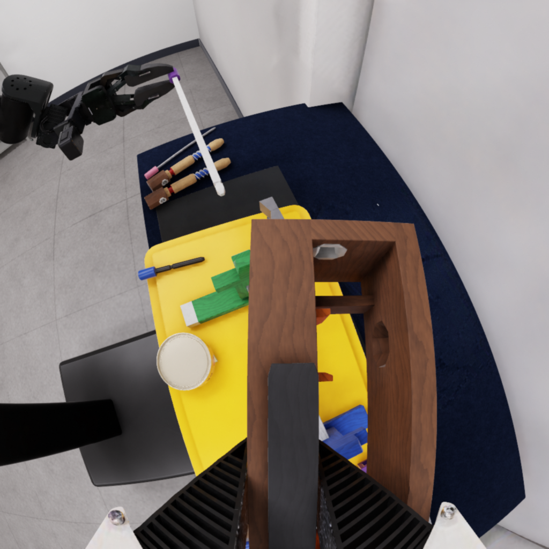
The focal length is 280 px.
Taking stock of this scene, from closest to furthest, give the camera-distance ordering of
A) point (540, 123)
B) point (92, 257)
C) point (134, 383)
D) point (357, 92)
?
point (540, 123)
point (357, 92)
point (134, 383)
point (92, 257)

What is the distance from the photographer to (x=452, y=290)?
506 millimetres

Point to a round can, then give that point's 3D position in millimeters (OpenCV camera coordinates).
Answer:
[193, 368], at (-102, 118, 328)

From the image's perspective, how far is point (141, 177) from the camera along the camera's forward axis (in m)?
0.617

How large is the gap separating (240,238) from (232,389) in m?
0.219

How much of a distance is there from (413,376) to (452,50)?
0.553 metres

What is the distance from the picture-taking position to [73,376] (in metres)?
0.904

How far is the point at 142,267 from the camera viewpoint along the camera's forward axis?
4.445ft

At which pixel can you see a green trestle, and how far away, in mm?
[212,308], 368 mm

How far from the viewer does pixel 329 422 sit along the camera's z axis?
1.030 feet

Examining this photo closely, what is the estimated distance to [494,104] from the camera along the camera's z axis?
299 mm

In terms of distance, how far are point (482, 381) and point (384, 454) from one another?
1.634 ft

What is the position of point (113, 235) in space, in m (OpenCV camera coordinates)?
(-0.936, -0.230, 1.429)

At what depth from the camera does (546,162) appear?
255 mm

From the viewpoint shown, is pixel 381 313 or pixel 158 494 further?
pixel 158 494

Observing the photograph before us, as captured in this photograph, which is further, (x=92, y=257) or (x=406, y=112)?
(x=92, y=257)

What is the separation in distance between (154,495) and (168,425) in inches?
22.04

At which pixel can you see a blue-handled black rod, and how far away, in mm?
(150, 272), 386 mm

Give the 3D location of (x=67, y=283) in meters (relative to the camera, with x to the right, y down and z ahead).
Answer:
(-1.225, 0.052, 1.330)

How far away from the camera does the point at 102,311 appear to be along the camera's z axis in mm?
1274

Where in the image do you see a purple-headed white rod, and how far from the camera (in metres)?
(208, 163), 0.300 metres
